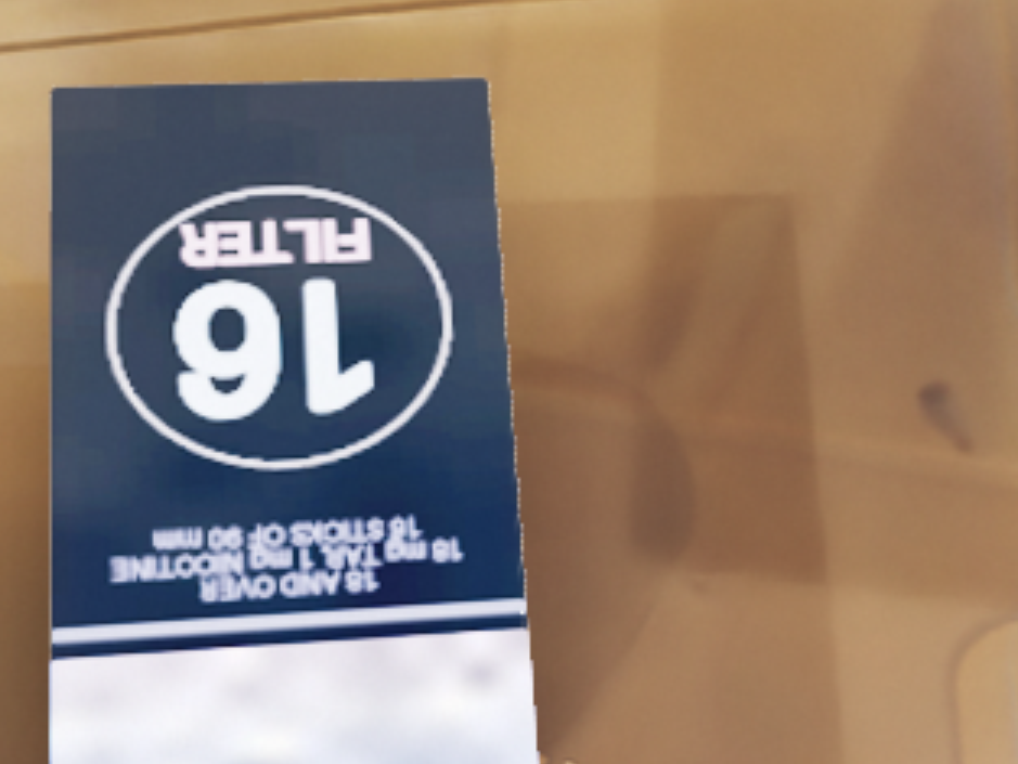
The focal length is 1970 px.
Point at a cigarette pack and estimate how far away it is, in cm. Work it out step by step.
Location: (232, 658)
Opposite edges: (48, 488), (516, 477)
Apparent size = sqrt((516 - 48)^2 + (488 - 477)^2) = 468 px
Physical size: about 5.5 cm
Depth = focal length * physical size / apparent size = 1970 * 5.5 / 468 = 23.2 cm
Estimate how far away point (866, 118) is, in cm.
31.1
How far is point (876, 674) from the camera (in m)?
0.284
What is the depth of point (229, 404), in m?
0.233
